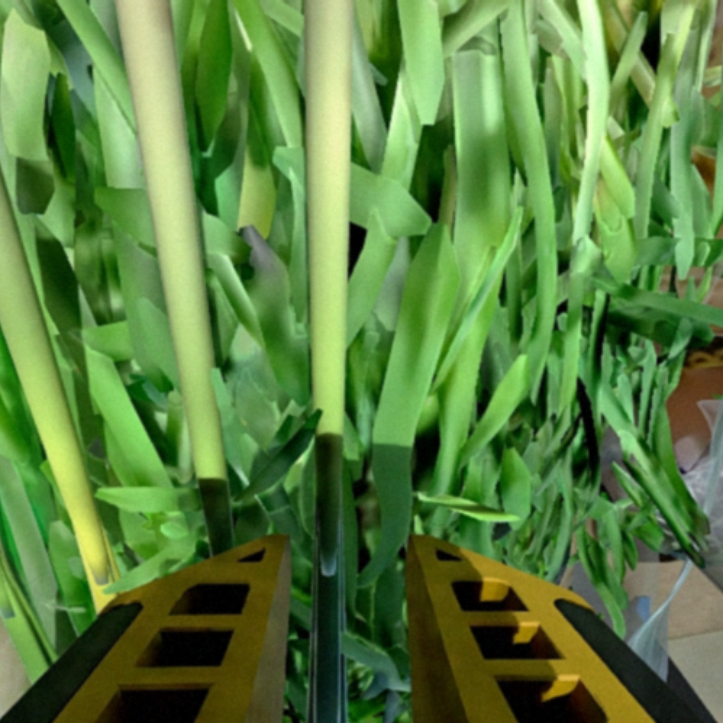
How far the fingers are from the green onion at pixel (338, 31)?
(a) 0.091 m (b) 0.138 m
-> a
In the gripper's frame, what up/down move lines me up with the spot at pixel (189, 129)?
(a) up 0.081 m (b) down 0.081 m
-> a
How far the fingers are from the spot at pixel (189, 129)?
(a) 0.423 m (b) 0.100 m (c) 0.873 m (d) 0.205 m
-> b
